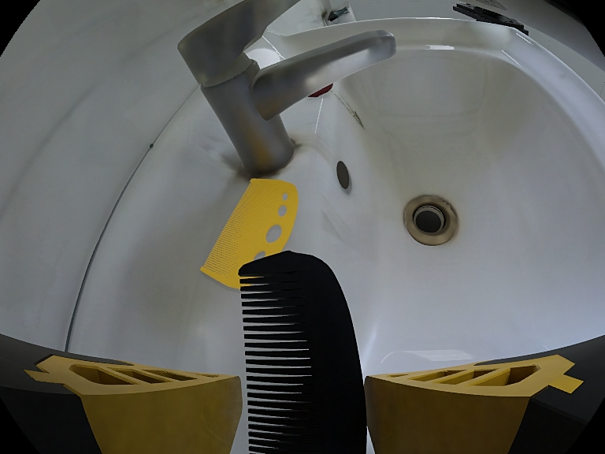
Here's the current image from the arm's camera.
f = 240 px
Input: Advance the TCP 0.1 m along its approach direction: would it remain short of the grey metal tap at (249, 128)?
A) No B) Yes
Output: A
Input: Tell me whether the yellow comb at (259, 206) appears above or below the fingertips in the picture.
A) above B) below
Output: A
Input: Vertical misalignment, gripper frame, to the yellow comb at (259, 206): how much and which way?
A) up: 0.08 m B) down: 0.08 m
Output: A
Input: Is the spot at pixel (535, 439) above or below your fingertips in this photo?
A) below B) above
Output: A
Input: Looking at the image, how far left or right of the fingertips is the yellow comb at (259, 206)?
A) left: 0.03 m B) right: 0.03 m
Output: A
